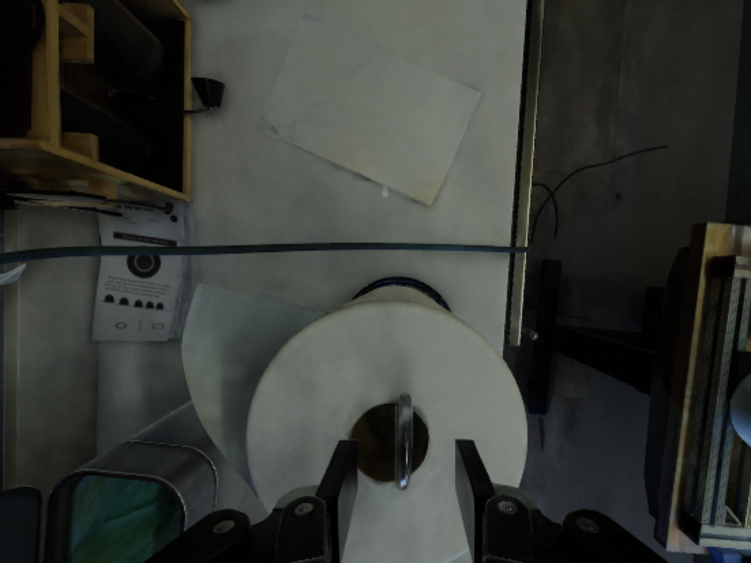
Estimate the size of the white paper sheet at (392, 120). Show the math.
Actual size ≈ 27.6 cm
Endpoints: (280, 70), (457, 149)
Apparent size = √((457 − 280)² + (149 − 70)²) = 194 px
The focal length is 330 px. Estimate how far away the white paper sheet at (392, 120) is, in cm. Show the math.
Distance from the camera = focal length × actual size ÷ apparent size = 330 × 27.6 ÷ 194 = 46.9 cm
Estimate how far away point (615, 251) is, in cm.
136.5
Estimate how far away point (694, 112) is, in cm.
134.7
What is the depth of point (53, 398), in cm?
42.1
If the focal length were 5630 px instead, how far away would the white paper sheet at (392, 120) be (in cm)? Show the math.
Distance from the camera = focal length × actual size ÷ apparent size = 5630 × 27.6 ÷ 194 = 801.0 cm
